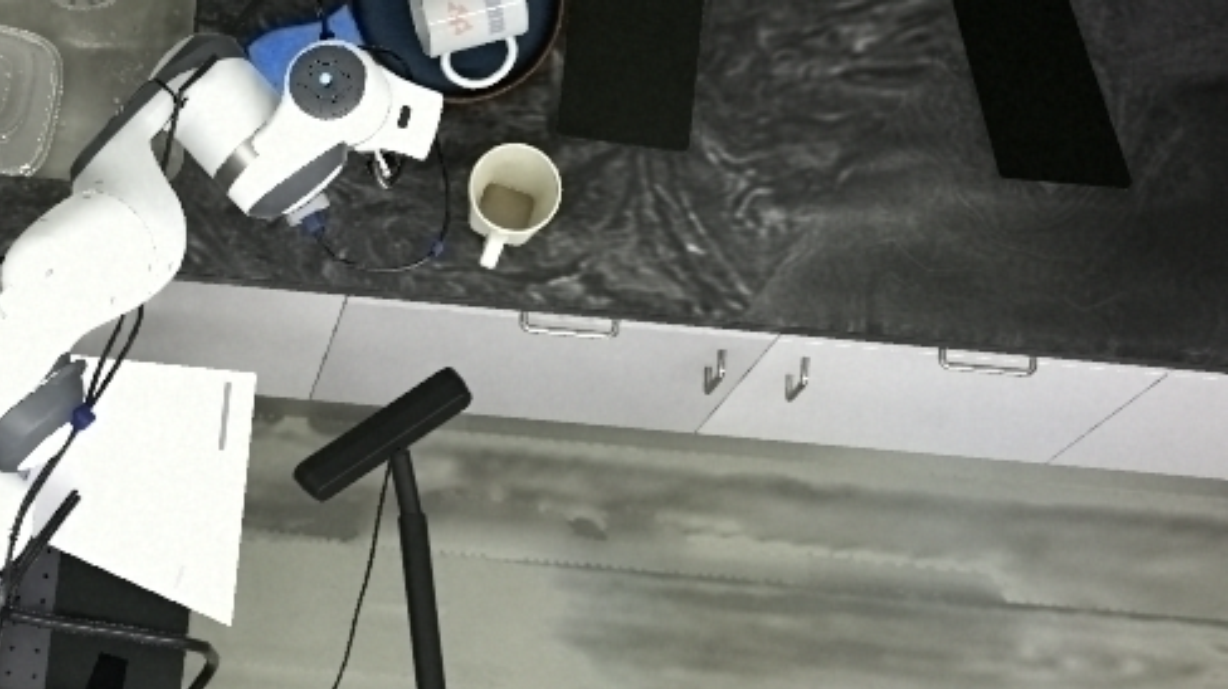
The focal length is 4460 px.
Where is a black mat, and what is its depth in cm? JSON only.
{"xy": [635, 91], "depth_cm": 450.5}
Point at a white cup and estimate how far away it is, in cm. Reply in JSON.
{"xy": [464, 28], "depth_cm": 442.2}
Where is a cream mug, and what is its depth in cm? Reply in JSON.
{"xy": [502, 189], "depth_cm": 447.5}
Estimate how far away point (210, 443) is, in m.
4.519
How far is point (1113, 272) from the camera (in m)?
4.529
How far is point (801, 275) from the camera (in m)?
4.499
